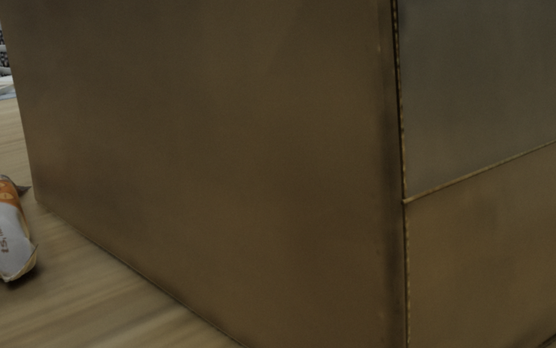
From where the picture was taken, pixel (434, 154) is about 123 mm away.
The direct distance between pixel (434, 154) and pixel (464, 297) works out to 36 mm.
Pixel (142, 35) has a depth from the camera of 179 mm.
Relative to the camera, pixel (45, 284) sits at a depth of 226 mm.
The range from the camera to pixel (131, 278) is 226 mm.
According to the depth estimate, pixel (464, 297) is 139 mm from the camera.
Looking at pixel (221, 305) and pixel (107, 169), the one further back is pixel (107, 169).
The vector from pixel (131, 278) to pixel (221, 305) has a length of 57 mm.
